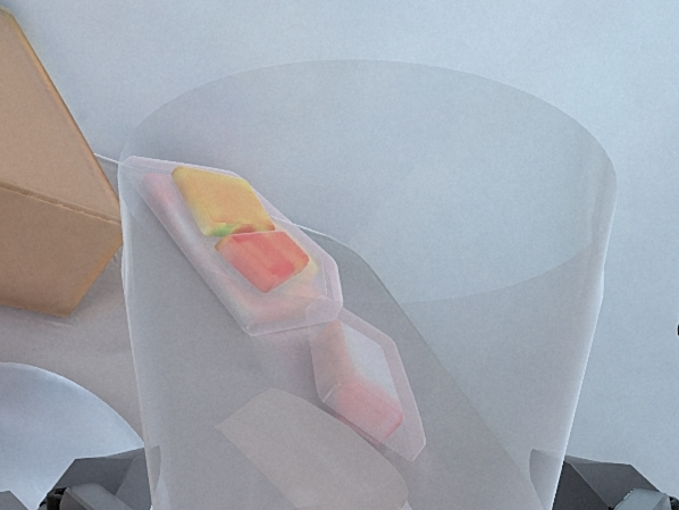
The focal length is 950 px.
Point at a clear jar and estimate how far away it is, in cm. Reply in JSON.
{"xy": [409, 233], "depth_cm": 22.9}
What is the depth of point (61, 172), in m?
0.373
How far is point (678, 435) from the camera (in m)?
0.563
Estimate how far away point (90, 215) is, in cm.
36.7
